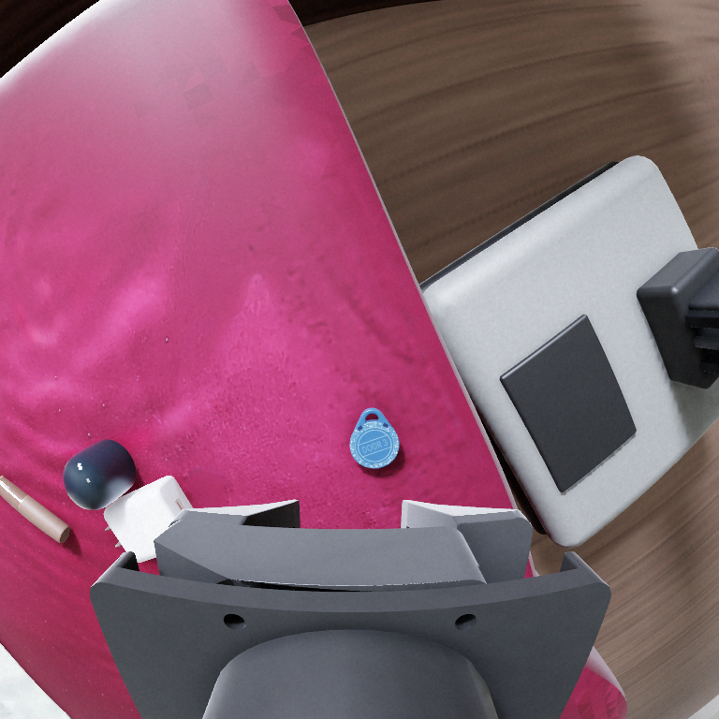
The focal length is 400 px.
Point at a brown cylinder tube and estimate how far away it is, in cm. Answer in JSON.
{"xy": [20, 500], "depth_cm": 21.3}
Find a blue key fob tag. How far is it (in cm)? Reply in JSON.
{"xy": [370, 440], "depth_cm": 21.5}
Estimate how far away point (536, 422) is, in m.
0.474
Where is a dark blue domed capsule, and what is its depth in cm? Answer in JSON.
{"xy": [96, 484], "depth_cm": 18.5}
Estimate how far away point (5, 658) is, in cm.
23.6
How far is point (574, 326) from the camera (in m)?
0.460
